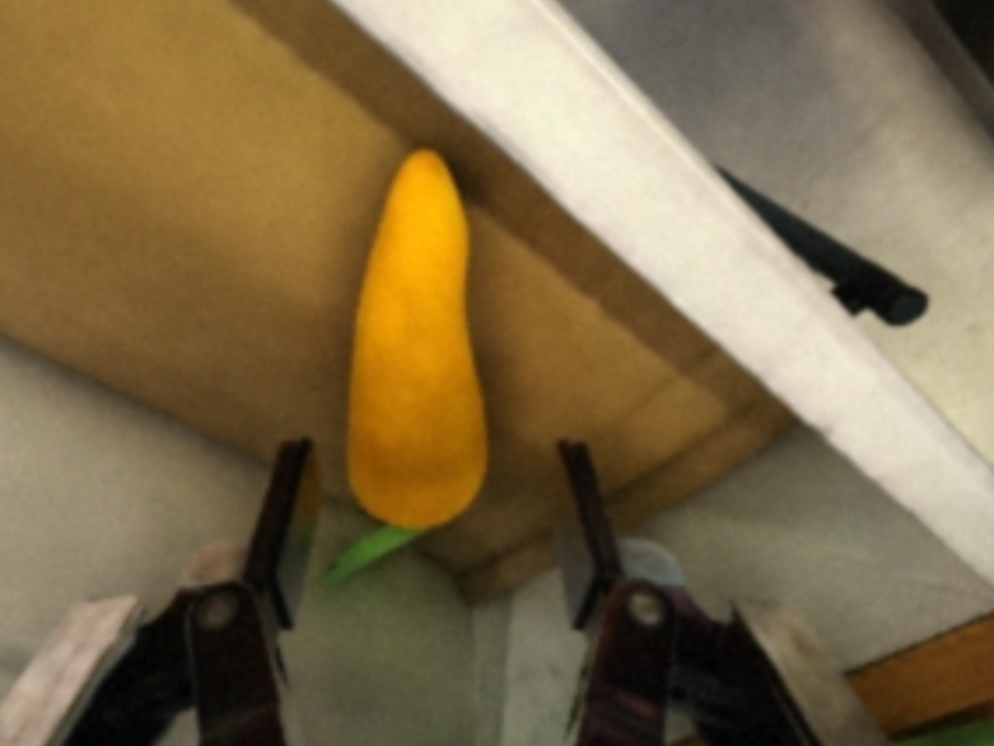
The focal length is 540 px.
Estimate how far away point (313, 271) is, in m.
0.143
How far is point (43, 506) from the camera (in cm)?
15.0
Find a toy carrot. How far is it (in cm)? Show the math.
Location: (407, 380)
Endpoints: (353, 364), (479, 382)
Apparent size = √((479 - 353)² + (382 - 364)²) = 127 px
Physical size ≈ 3.2 cm
Depth = focal length × physical size / apparent size = 540 × 3.2 / 127 = 13.6 cm
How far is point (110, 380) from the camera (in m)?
0.182
